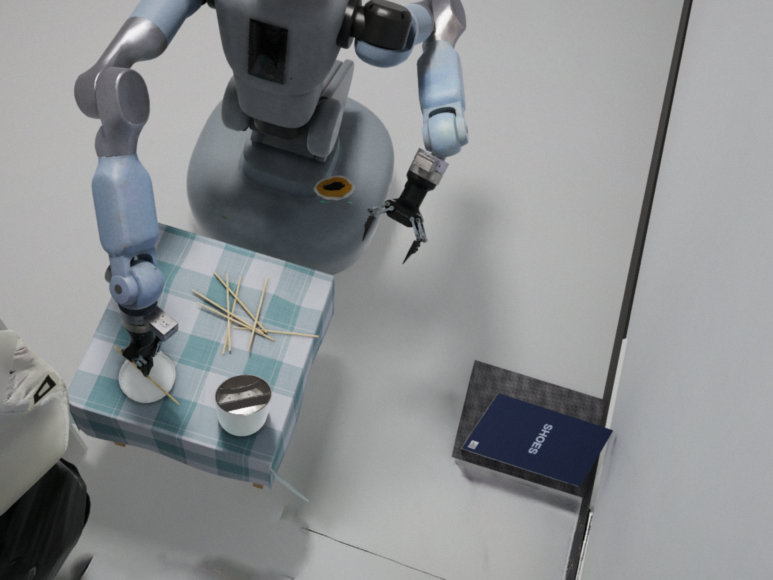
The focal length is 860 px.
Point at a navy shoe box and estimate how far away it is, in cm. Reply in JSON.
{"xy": [501, 435], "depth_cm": 228.3}
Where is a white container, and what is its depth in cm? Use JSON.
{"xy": [243, 391], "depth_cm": 185.6}
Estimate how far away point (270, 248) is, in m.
2.351
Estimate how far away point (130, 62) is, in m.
1.612
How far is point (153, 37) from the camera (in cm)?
162.5
